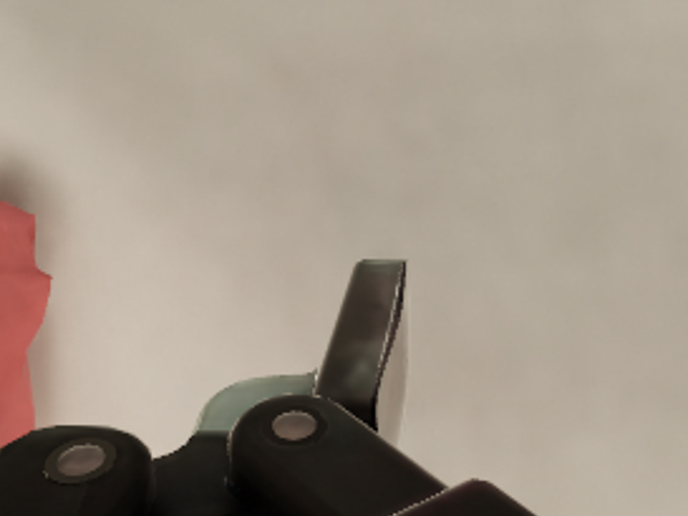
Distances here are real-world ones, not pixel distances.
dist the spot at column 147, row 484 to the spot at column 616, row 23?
Around 20.2 centimetres.
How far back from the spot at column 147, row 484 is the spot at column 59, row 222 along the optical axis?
Around 15.7 centimetres.
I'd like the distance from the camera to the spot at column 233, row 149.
Around 27.2 centimetres.
